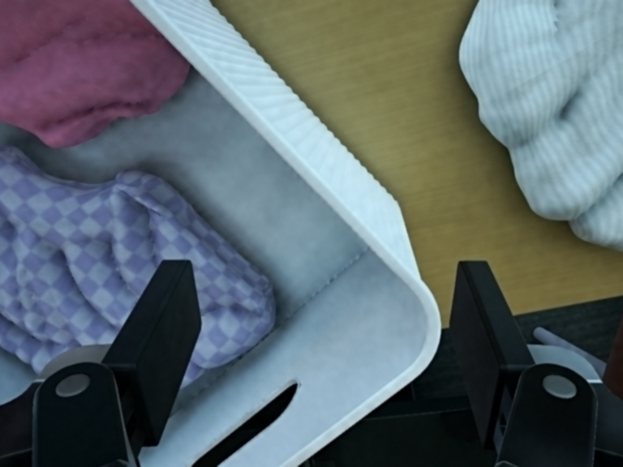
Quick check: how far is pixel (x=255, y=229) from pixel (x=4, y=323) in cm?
Taking depth into account, pixel (x=255, y=229) and pixel (x=4, y=323) are 18.0 centimetres apart.
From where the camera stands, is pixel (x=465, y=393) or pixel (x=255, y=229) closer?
Of pixel (x=465, y=393) and pixel (x=255, y=229), the one in front from the camera's view is pixel (x=255, y=229).
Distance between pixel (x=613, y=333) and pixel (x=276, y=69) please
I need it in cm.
The 3D distance between pixel (x=613, y=333) and pixel (x=276, y=69) comes to 114.9 centimetres.
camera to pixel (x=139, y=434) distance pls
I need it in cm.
The camera is separated from pixel (x=139, y=434) by 9.5 centimetres.
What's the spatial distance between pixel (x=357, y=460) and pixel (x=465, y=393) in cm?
A straight line from pixel (x=357, y=460) to pixel (x=465, y=393) would be 94.5 centimetres long.
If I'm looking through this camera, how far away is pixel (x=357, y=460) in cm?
Relative to the camera, pixel (x=357, y=460) sits at a depth of 38.0 centimetres.
